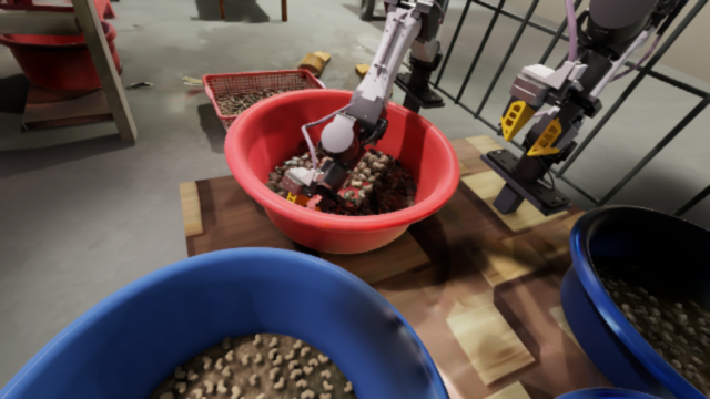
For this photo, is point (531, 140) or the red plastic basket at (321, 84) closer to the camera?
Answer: point (531, 140)
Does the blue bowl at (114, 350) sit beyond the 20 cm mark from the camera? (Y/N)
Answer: Y
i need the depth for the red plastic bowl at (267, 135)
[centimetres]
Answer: 70 cm
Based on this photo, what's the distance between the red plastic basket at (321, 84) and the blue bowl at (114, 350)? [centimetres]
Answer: 84 cm
